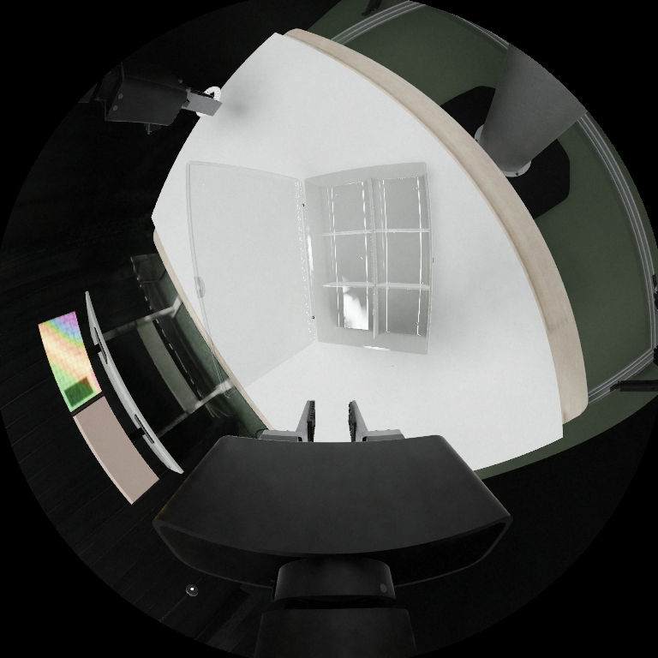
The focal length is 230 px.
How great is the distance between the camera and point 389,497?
7.5 cm

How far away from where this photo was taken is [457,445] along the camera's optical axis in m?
0.282

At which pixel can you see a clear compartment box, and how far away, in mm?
[389, 272], 246 mm

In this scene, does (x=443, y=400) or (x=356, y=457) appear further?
(x=443, y=400)

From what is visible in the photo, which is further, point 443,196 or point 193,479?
point 443,196

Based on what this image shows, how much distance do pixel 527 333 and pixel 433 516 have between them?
0.783ft

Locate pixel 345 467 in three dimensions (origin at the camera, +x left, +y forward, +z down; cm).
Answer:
(-0.8, 9.8, 6.6)

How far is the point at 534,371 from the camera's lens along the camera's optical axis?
0.667 feet

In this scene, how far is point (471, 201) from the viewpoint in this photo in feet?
0.597

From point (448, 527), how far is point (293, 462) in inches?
3.02

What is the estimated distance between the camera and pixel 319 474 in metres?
0.093

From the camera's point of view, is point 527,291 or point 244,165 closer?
point 527,291

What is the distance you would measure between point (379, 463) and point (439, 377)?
20.0 cm

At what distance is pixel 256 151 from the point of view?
0.257 m

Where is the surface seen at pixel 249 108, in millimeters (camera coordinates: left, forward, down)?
(123, 231, -342)

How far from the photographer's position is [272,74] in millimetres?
194

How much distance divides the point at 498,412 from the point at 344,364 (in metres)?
0.227

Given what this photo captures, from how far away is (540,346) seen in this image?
0.192 m
